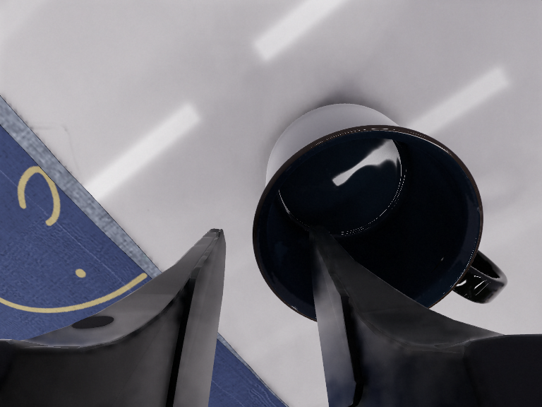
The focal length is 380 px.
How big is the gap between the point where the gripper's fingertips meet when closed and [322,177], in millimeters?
90

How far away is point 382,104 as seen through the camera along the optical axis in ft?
0.689

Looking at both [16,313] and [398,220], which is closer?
[398,220]

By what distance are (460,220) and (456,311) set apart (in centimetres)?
13.7

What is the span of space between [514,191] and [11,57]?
0.978ft

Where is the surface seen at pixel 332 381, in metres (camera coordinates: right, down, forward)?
(0.017, 0.050, 0.107)

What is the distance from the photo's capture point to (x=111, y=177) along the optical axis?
9.06 inches

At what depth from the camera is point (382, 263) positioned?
0.663 feet

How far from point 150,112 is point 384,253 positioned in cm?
15.4

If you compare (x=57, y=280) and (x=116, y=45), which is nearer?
(x=116, y=45)

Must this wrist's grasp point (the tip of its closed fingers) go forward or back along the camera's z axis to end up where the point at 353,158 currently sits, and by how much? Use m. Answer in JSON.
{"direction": "forward", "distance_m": 0.076}

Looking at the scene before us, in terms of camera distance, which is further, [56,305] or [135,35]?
[56,305]

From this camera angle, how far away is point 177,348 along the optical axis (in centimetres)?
8.9

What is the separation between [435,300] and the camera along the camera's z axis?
16.4 centimetres

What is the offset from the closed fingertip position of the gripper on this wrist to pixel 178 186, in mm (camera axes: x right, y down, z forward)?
(-55, -17, 90)

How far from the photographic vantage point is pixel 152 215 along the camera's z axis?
9.44 inches

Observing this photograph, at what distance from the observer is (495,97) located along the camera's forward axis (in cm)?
20.7

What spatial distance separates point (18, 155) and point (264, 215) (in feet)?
0.551

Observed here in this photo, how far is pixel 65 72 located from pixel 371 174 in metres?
0.181

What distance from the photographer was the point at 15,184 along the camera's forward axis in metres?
0.232

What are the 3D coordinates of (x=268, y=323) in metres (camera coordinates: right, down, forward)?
(-0.002, 0.087, 0.272)

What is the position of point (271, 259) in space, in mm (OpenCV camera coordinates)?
(0, 24, 163)

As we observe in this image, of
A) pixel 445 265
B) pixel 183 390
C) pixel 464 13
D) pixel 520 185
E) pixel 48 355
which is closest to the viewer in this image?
pixel 48 355

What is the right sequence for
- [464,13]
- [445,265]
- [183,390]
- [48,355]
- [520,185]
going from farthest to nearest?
[520,185]
[464,13]
[445,265]
[183,390]
[48,355]

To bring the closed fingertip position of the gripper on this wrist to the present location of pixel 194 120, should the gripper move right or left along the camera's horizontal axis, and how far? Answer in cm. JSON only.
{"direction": "left", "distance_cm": 4.2}

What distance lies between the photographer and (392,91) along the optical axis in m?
0.207

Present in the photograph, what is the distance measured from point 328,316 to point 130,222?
173 mm
